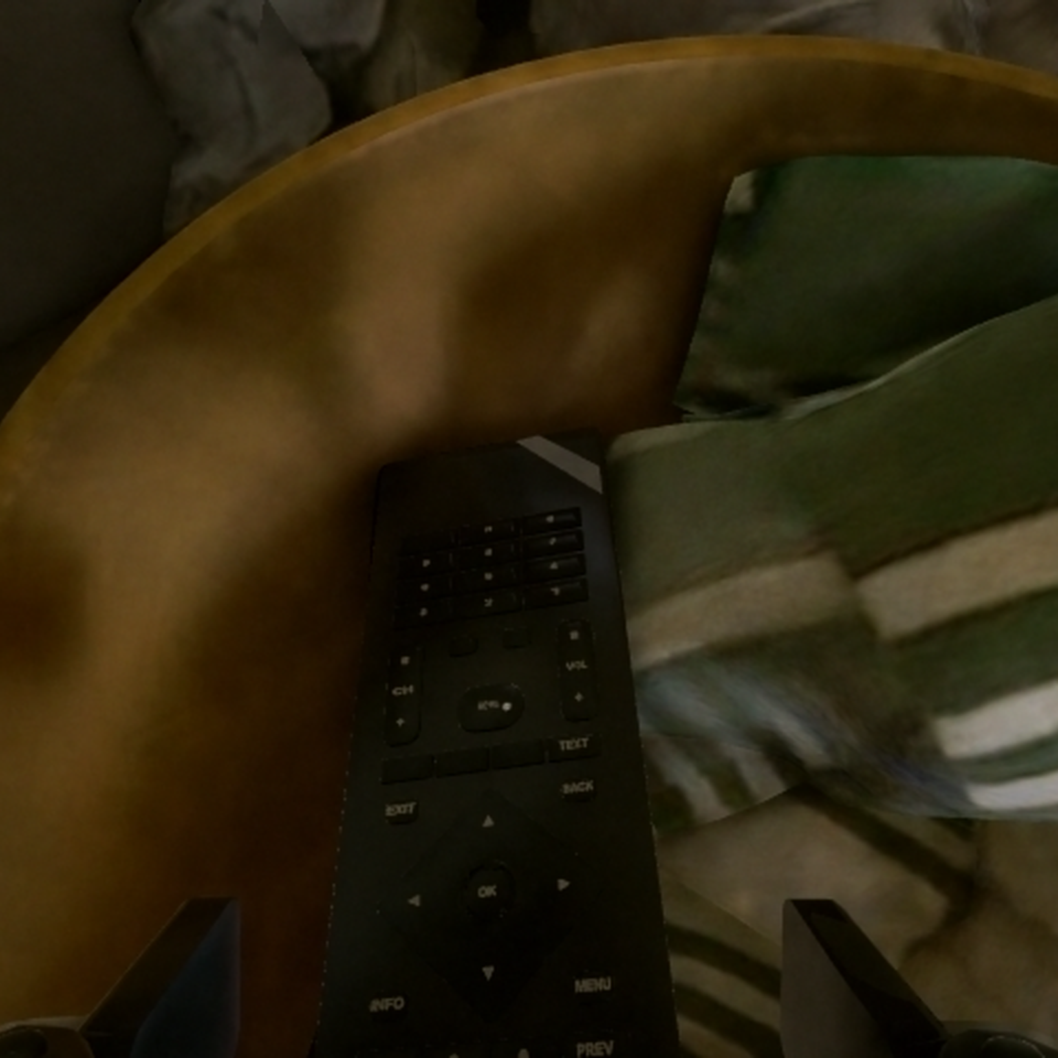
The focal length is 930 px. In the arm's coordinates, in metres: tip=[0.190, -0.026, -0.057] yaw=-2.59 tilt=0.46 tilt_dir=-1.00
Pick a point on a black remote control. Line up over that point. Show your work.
Black remote control: at (481, 796)
Spot straight below the gripper: (510, 946)
Error right in the picture ≈ -0.005 m
Error up in the picture ≈ 0.024 m
Picture right, in the arm's axes = (cos(yaw), sin(yaw)) = (cos(-2.59), sin(-2.59)) = (-0.852, -0.524)
Picture up, in the arm's axes = (-sin(yaw), cos(yaw)) = (0.524, -0.852)
Move = error right × picture right + error up × picture up = -0.005 × (-0.852, -0.524) + 0.024 × (0.524, -0.852) = (0.017, -0.018) m
New position = tip + move = (0.190, -0.026) + (0.017, -0.018) = (0.207, -0.044) m
Length of the move = √(0.017² + (-0.018)²) = 0.025 m
Lined up before the move (within 0.02 m)? 0.025 ≥ 0.02, so no
